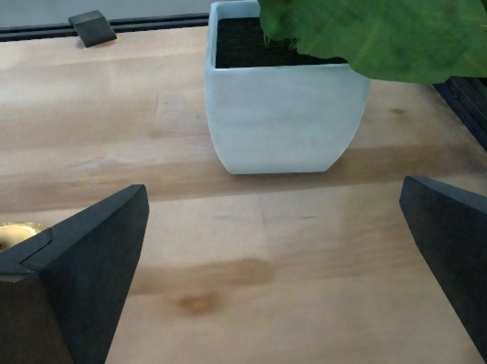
### State the gripper-frame displacement from the fingertips to the spot at x=319, y=34. Reply in plain English.
The fingertips need to go 13 mm right, 47 mm up and 18 mm forward.

### State the gripper-frame displacement from the fingertips to the spot at x=453, y=103. Reply in plain English.
The fingertips need to go 115 mm right, 3 mm up and 106 mm forward.

### Left/right offset of the spot at x=485, y=186 with respect to the end effector? Reply in plain English.
I'd say 109 mm right.

### What's the camera depth reading for the spot at x=485, y=186? Reply in plain English.
167 mm.

